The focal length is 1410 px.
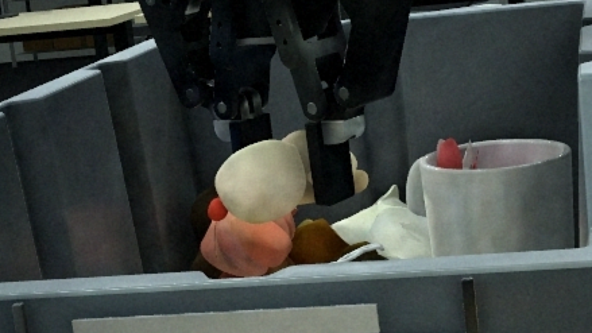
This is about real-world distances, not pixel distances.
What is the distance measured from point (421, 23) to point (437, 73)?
0.029 metres

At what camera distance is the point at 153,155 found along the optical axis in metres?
0.760

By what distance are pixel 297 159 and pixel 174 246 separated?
0.178 m

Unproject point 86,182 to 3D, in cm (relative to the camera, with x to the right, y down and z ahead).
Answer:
(-9.8, 0.8, 66.5)

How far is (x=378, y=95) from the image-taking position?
1.960 ft

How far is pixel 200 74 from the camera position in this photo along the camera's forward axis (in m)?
0.659

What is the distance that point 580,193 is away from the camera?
499 millimetres

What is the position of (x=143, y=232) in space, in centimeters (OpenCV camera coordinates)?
(-8.1, 3.5, 75.0)

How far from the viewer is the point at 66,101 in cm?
65.4

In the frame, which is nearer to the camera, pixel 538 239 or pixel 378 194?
pixel 538 239

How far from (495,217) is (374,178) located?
0.127 meters

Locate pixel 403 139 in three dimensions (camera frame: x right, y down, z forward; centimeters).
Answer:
(6.2, -1.5, 80.9)

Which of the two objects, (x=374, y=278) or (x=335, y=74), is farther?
(x=335, y=74)

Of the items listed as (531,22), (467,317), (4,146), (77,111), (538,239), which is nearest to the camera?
(467,317)

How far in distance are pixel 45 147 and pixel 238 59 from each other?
0.094 meters

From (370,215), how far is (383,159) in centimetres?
4.5

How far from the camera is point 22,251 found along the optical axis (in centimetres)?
58.7

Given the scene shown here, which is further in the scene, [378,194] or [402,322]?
[378,194]

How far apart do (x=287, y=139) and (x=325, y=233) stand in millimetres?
148

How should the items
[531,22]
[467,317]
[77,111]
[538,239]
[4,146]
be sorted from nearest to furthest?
[467,317], [4,146], [77,111], [538,239], [531,22]

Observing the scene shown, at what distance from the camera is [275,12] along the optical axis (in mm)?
599

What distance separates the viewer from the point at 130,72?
0.742m

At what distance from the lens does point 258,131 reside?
0.645 metres
